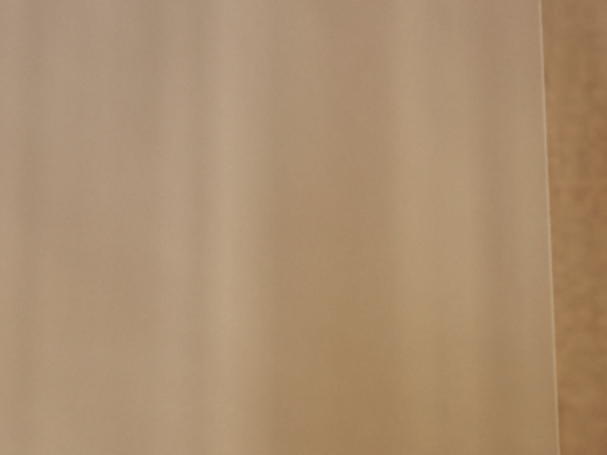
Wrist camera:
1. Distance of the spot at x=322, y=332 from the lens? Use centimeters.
Roughly 8.1 cm.
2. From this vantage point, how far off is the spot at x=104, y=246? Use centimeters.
Roughly 8.5 cm.
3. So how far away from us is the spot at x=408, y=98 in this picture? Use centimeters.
Roughly 8.3 cm.
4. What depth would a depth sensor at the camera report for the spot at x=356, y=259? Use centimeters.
Roughly 8.2 cm.
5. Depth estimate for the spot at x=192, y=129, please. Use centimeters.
Roughly 8.6 cm.
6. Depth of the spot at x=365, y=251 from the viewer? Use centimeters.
Roughly 8.2 cm.
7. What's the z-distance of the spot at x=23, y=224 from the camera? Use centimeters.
Roughly 8.6 cm.
